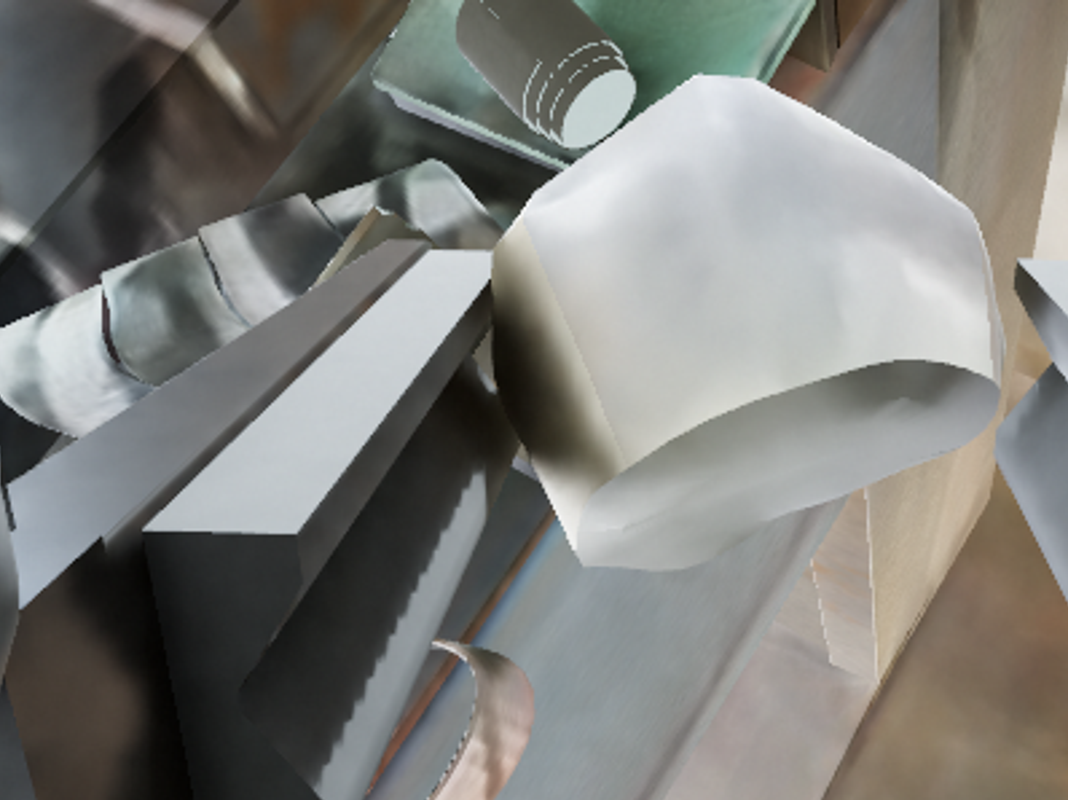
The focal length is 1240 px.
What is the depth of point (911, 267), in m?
0.102
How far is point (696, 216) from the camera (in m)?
0.096
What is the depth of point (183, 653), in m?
0.062
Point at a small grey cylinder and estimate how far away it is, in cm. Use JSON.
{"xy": [516, 57], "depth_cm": 33.4}
